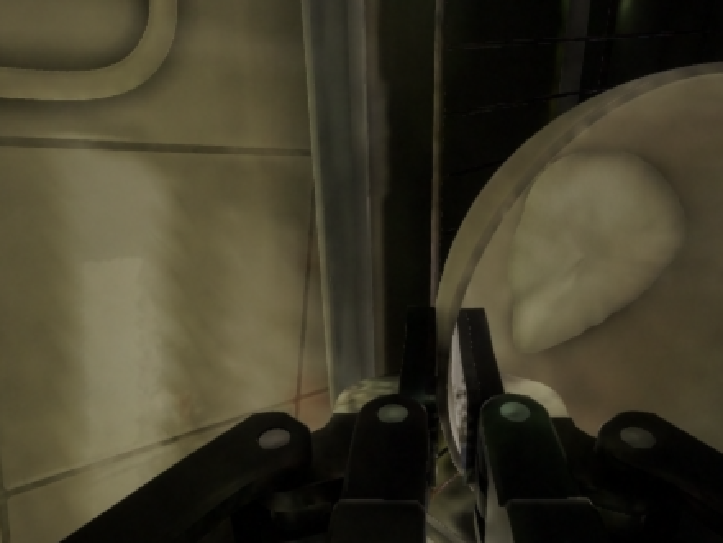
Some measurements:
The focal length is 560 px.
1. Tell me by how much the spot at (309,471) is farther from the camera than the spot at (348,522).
0.021 metres
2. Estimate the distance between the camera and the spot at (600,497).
0.084 metres
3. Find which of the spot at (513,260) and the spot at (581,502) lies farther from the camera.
the spot at (513,260)
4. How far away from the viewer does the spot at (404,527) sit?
0.068 metres
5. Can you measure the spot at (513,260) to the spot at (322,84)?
0.082 metres
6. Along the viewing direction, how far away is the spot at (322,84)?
0.175 metres
